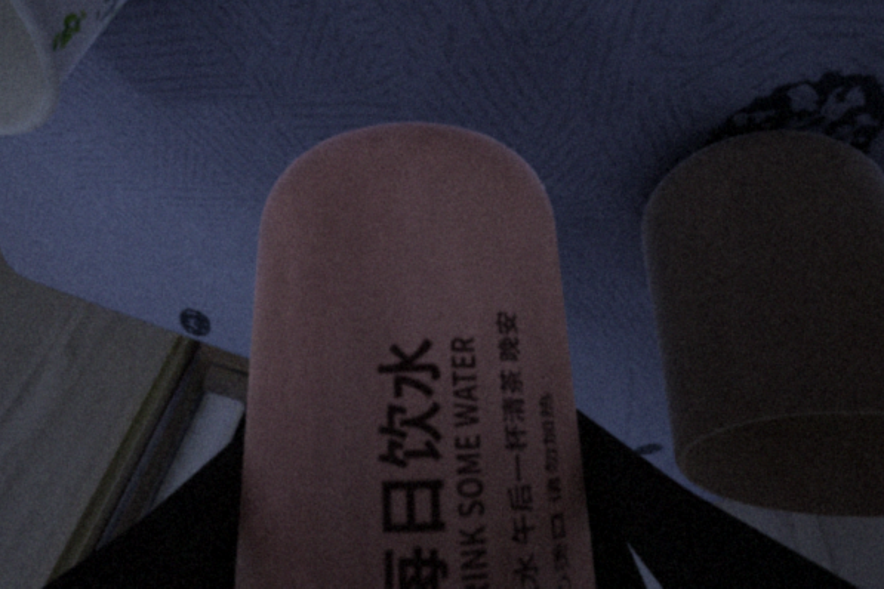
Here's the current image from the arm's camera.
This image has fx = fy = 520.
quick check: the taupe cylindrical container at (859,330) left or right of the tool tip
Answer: right
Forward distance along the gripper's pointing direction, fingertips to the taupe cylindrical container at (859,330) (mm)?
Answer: 20 millimeters
